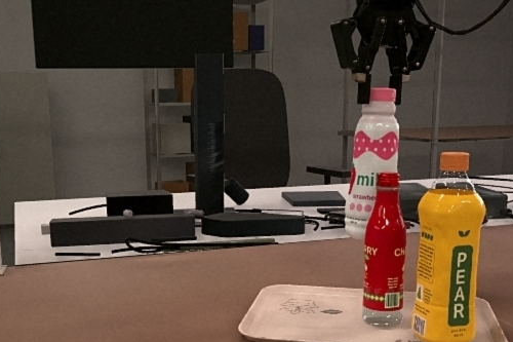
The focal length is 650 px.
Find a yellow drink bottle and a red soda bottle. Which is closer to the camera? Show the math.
Yellow drink bottle: at (439, 252), depth ≈ 72.0 cm
Red soda bottle: at (385, 290), depth ≈ 79.9 cm
Compare the depths: 72.0 < 79.9
Closer to the camera: yellow drink bottle
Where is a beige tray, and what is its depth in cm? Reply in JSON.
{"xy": [330, 319], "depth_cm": 84.1}
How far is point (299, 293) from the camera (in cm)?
95.1
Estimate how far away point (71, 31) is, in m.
1.310
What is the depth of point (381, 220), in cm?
78.8
